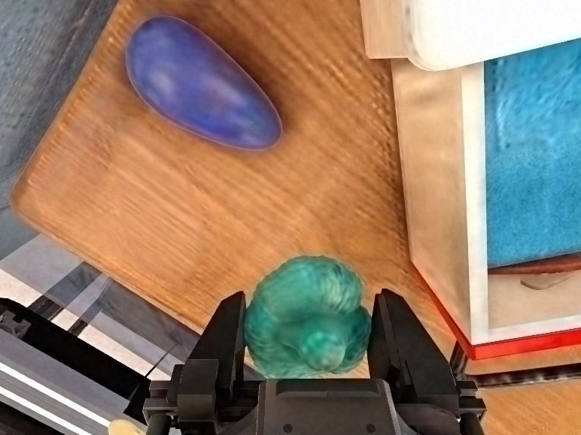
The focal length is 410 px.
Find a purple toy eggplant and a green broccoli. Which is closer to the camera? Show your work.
Purple toy eggplant: at (200, 97), depth ≈ 17.0 cm
Green broccoli: at (292, 336), depth ≈ 13.9 cm
Compare the depths: 13.9 < 17.0
Answer: green broccoli
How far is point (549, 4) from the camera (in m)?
0.098
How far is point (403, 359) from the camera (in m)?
0.123
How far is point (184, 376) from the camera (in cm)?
11.6
